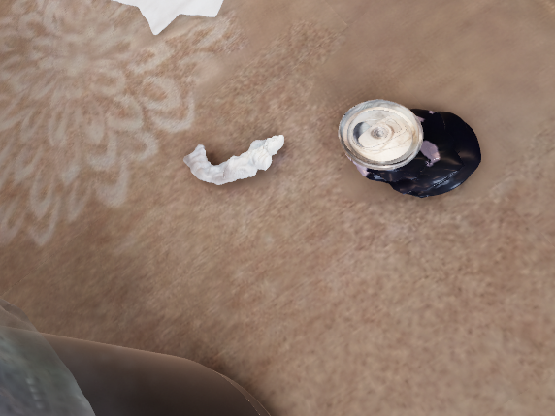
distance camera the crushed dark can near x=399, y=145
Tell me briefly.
About 33.5 centimetres.

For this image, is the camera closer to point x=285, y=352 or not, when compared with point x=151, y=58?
yes

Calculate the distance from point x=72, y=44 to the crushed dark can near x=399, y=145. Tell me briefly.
46.2 centimetres

